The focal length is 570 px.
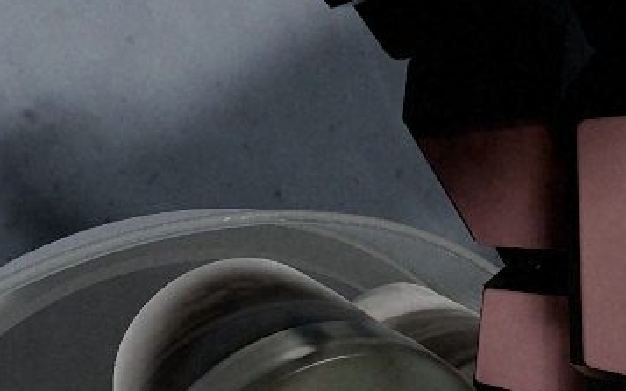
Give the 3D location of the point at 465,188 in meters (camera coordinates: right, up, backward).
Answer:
(0.028, 0.001, -0.103)

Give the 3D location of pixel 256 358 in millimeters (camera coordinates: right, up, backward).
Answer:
(-10, -28, -96)

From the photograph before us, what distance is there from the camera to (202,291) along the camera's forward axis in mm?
136

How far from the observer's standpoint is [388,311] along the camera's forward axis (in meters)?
0.195

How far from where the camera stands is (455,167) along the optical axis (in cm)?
10.0

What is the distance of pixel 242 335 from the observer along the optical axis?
0.361ft

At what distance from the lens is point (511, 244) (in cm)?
10.9

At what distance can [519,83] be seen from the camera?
0.284 feet

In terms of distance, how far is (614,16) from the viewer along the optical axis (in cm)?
7.0

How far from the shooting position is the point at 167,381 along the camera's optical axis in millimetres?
108

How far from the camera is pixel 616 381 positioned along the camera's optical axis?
0.070m

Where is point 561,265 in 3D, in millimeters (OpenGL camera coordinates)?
(50, -14, -116)
